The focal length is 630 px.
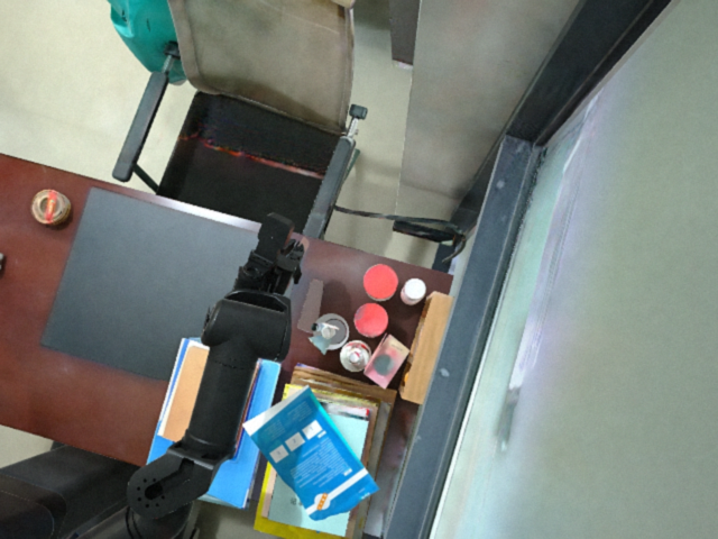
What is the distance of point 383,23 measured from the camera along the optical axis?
2273mm

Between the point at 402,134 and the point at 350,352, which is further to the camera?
the point at 402,134

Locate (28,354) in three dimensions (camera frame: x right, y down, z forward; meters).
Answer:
(-0.750, 0.192, 1.430)

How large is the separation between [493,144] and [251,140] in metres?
0.842

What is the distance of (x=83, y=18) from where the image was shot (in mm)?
2313

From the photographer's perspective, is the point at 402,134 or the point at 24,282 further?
the point at 402,134

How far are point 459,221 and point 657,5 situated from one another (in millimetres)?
1225

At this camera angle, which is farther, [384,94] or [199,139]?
[384,94]

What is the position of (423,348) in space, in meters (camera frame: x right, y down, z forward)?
(0.123, 0.151, 1.205)

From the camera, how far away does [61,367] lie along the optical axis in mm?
1424

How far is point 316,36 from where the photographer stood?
4.489 feet

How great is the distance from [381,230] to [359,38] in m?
0.704

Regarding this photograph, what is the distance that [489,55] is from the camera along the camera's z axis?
0.848m

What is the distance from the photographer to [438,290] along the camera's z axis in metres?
1.414

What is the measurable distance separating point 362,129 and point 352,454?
1383 millimetres

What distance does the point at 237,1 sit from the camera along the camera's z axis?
4.588ft

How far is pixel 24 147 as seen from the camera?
2.270m
